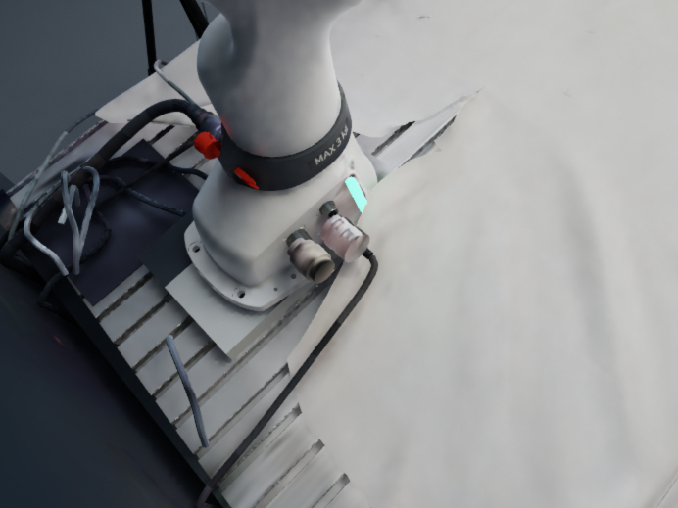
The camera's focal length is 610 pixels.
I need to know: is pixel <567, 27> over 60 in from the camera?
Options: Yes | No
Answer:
No
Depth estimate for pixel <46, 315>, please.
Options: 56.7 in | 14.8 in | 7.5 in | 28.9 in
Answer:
28.9 in
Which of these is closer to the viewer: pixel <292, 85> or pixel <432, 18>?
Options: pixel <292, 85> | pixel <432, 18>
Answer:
pixel <292, 85>
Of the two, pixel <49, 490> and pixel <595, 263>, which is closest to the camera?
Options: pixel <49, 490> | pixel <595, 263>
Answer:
pixel <49, 490>
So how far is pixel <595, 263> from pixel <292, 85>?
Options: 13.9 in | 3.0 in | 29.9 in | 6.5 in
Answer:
13.9 in
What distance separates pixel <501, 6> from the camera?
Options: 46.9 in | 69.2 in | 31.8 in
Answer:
31.8 in
